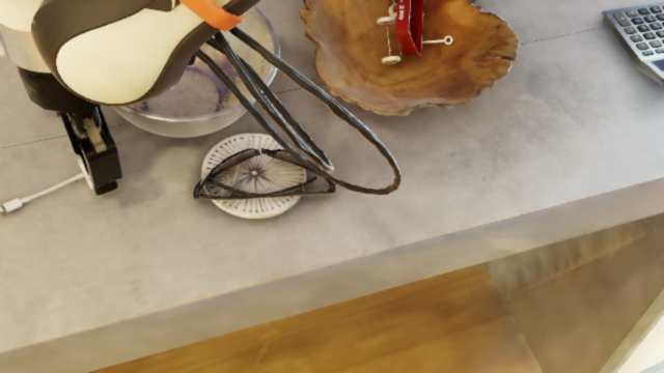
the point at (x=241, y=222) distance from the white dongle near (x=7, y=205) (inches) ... 8.6
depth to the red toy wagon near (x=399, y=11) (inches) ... 39.4
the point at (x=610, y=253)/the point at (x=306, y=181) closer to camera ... point at (x=306, y=181)
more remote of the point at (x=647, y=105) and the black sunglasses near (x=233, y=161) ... point at (x=647, y=105)
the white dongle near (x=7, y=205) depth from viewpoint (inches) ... 33.7
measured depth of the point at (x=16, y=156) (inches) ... 35.5
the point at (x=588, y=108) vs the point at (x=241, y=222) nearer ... point at (x=241, y=222)
